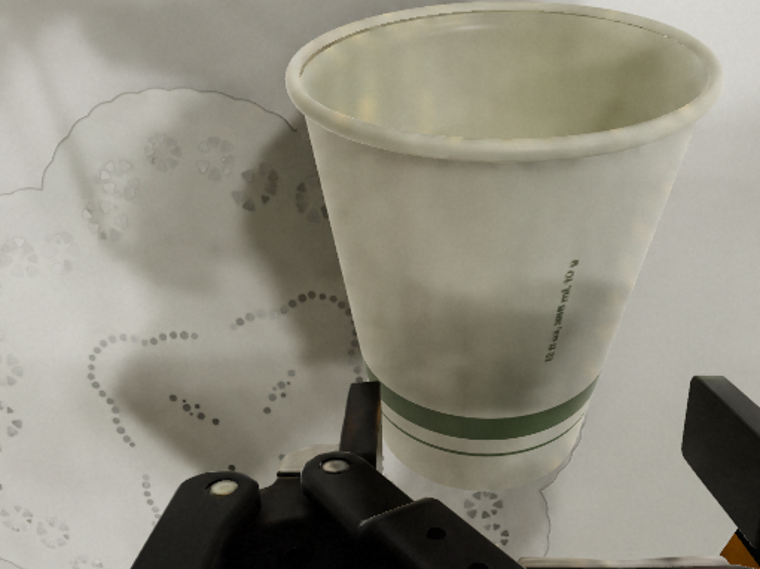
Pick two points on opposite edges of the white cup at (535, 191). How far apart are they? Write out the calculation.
Physical size ≈ 10.6 cm
Edges: (483, 1), (592, 394)
Size in the image = √((592 − 483)² + (394 − 1)²) = 408 px
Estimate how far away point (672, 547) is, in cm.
26.9
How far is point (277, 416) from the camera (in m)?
0.251
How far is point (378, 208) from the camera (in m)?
0.132
